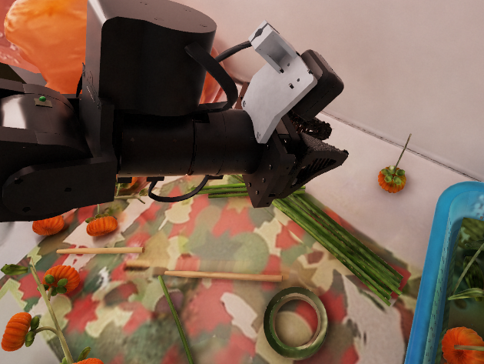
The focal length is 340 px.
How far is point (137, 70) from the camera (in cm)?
20.1
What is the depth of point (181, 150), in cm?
24.6
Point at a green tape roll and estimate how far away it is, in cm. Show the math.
Position in the image: (286, 353)
Edges: (263, 323), (328, 323)
Size in the image = 328 - 263 = 65 px
Actual size ≈ 6.2 cm
Distance = focal length · actual size / size in the image = 340 · 6.2 / 65 = 32.4 cm
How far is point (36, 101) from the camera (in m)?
0.207
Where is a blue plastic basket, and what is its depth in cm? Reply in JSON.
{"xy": [454, 198], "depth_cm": 33.0}
